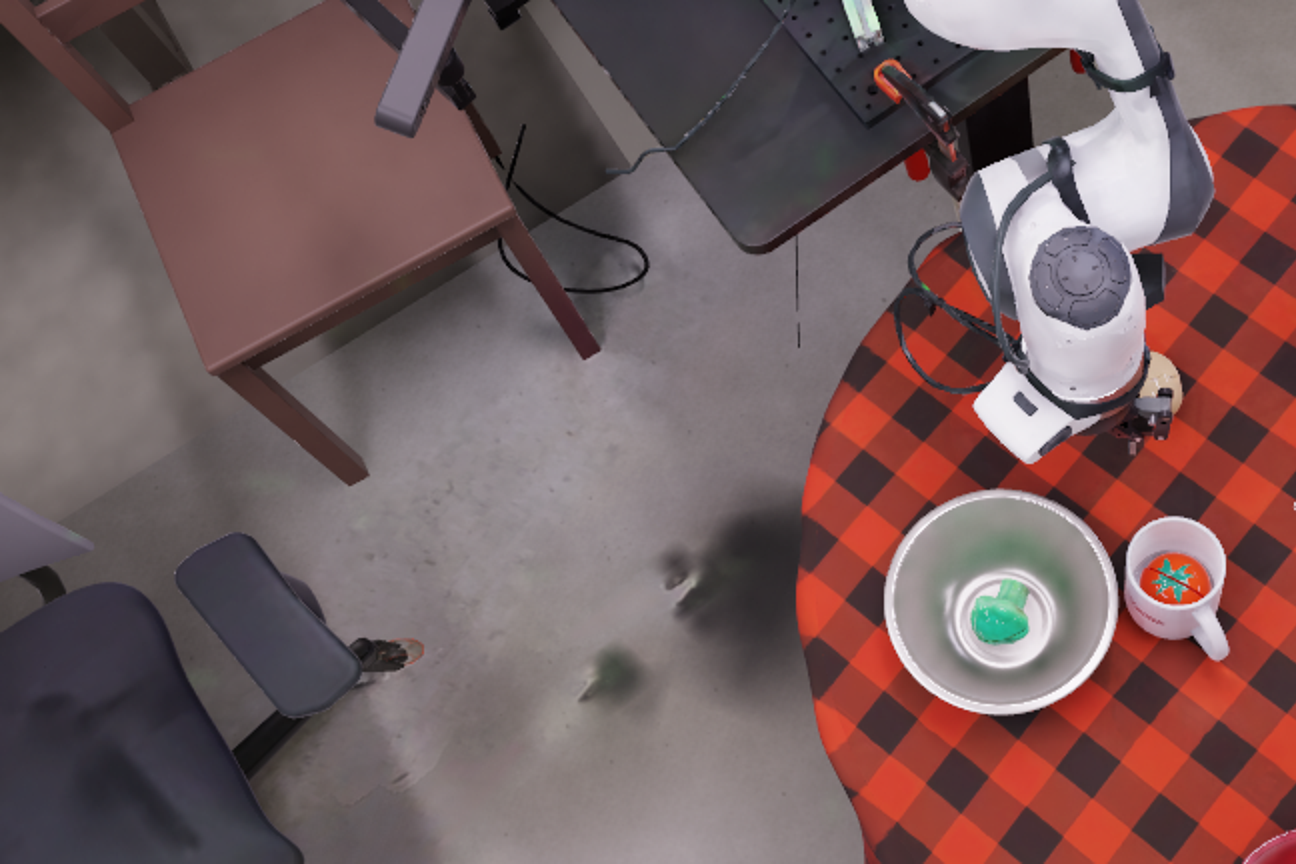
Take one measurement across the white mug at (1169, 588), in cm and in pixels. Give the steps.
Actual span ≈ 8.5 cm
Opposite edges: (1124, 589), (1221, 587)
Apparent span = √((1221 − 1124)² + (589 − 587)²) = 97 px
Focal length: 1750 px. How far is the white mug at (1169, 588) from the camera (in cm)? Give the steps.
Distance from the camera = focal length × actual span / apparent span = 1750 × 8.5 / 97 = 153.4 cm
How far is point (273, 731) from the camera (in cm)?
231.0
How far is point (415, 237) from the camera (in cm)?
217.0
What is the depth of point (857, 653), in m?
1.589
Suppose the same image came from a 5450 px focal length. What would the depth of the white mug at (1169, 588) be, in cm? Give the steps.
Distance from the camera = focal length × actual span / apparent span = 5450 × 8.5 / 97 = 477.6 cm
